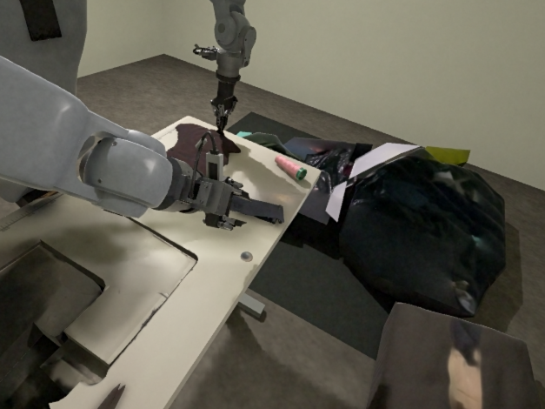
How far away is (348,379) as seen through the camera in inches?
47.72

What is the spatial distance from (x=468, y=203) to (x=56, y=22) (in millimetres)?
2104

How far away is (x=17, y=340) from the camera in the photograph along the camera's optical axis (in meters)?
0.423

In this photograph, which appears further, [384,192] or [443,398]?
[384,192]

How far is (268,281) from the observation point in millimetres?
1458

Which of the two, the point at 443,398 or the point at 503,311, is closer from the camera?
the point at 443,398

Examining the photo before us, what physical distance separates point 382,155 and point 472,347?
1.156 meters

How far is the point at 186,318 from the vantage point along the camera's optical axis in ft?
1.618

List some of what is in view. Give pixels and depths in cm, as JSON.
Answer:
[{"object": "pink thread cone", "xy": [295, 170], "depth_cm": 82.7}]

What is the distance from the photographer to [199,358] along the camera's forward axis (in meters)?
0.472

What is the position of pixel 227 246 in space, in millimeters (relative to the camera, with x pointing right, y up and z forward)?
(-101, -92, 621)

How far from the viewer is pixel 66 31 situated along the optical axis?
1.782ft

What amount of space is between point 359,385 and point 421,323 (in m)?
0.354

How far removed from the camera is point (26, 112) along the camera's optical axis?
22.8 cm

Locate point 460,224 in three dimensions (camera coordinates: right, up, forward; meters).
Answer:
(1.050, -0.107, 1.689)

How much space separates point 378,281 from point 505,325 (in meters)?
0.730

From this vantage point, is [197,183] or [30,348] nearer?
[197,183]

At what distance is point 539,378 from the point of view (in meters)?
1.407
